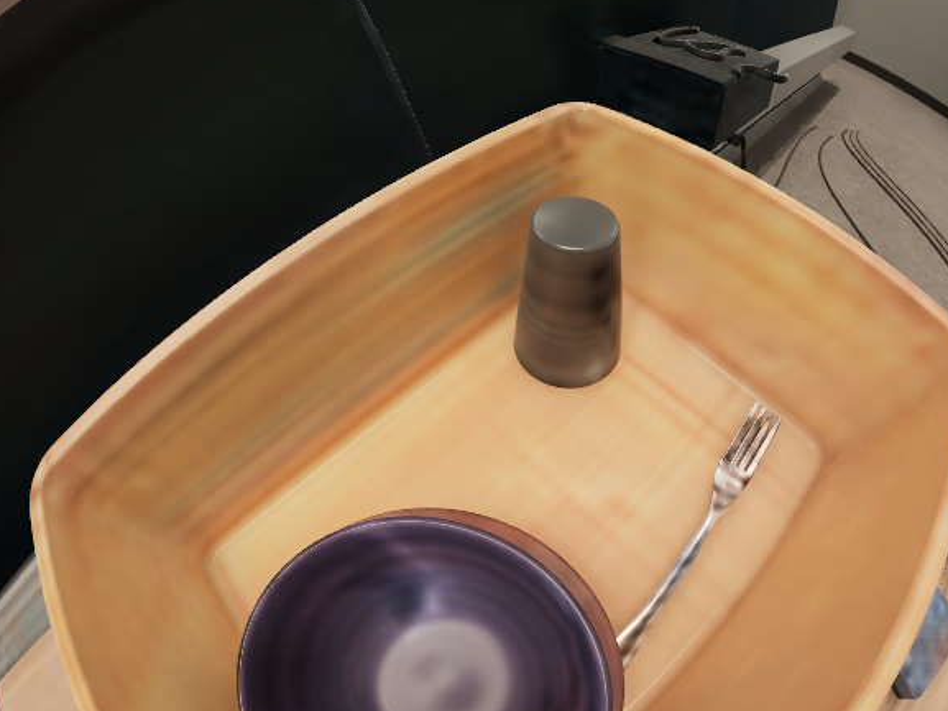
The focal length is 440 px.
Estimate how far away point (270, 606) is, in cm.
14.6
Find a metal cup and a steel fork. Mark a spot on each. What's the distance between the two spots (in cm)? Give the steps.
Metal cup: pixel (566, 314), depth ≈ 23.9 cm
Steel fork: pixel (735, 483), depth ≈ 23.6 cm
Difference across the image ≈ 14.7 cm
Depth difference = 23.9 - 23.6 = 0.3 cm
Total distance = √(difference across the image² + depth difference²) = √(14.7² + 0.3²) = 14.7 cm
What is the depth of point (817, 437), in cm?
24.1
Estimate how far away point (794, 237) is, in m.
0.194
